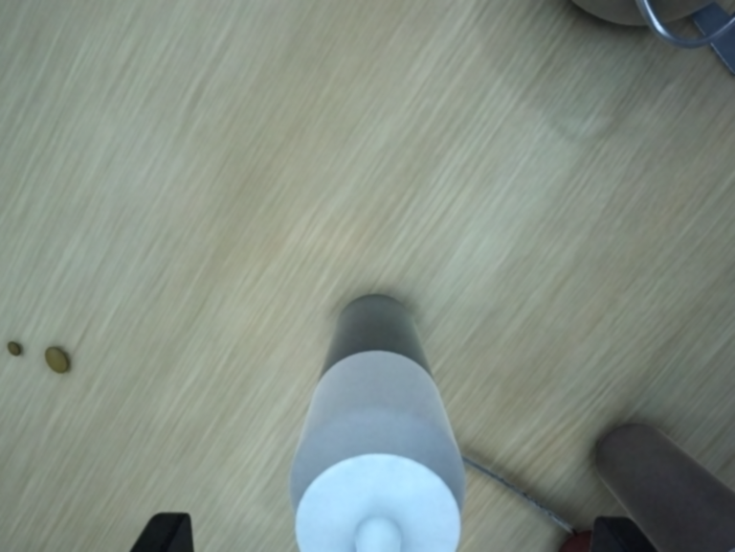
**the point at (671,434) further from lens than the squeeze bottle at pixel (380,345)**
yes

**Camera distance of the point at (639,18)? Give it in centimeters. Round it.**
approx. 19 centimeters

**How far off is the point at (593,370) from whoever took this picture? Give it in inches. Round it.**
approx. 10 inches

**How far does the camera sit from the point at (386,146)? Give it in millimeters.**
approx. 225 millimeters

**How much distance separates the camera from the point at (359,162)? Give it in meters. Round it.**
approx. 0.23 meters

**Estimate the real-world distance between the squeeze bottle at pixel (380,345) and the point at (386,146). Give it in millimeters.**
approx. 122 millimeters

